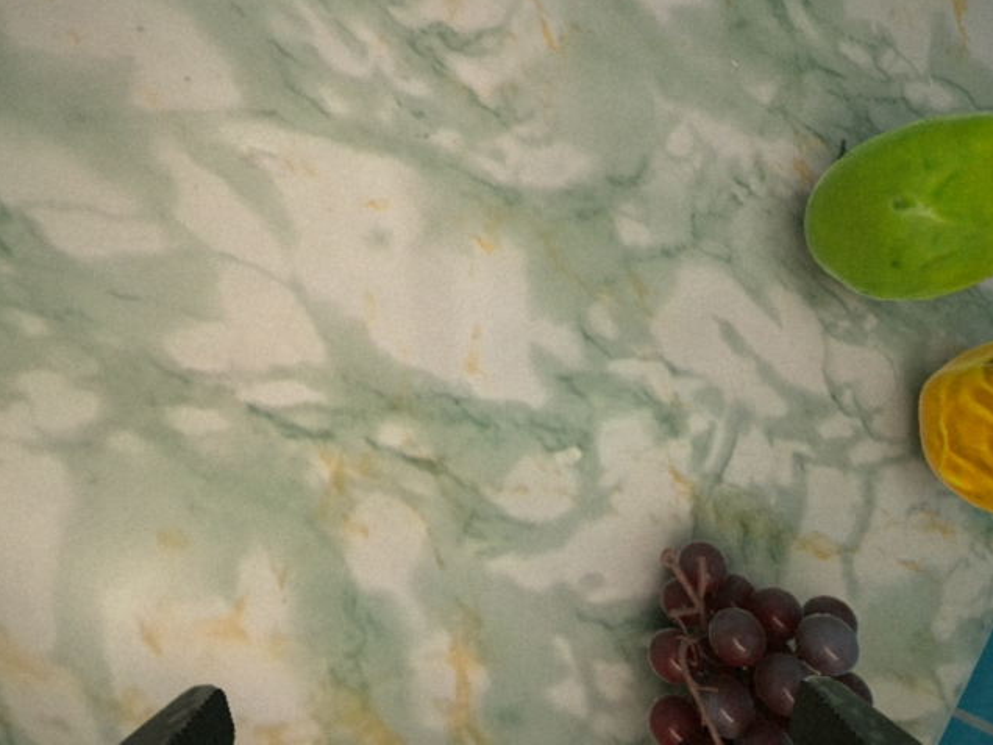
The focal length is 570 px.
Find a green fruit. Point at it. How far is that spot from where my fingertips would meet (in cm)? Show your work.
Where the fingertips would meet: pixel (509, 704), depth ~ 9.2 cm
Green fruit: pixel (917, 224), depth ~ 18.5 cm
Forward = object depth - fingertip depth = 18.5 - 9.2 = 9.3 cm
Right of the fingertips ~ 13.6 cm
Down from the fingertips ~ -10.2 cm
Total distance = sqrt(forward**2 + right**2 + down**2) = sqrt(9.3**2 + 13.6**2 + (-10.2)**2) = 19.4 cm
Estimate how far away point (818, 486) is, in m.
0.246
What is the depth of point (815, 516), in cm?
24.6
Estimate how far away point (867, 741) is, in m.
0.074
